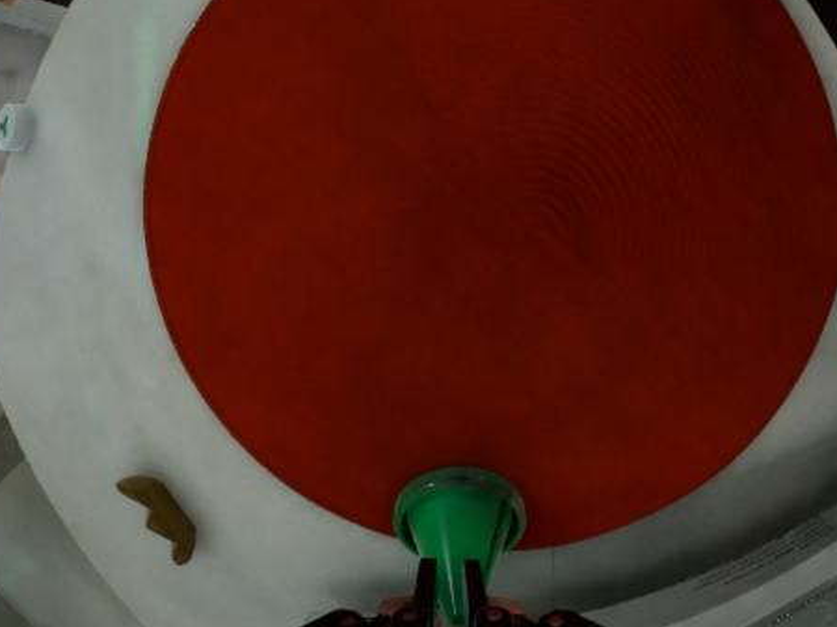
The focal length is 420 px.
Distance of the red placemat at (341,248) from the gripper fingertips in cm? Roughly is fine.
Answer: 15 centimetres
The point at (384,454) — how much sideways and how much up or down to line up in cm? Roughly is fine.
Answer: 3 centimetres to the left; 4 centimetres up
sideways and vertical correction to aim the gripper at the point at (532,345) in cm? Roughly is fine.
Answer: 4 centimetres to the right; 10 centimetres up
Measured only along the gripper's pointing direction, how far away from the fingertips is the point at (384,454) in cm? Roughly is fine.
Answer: 5 centimetres
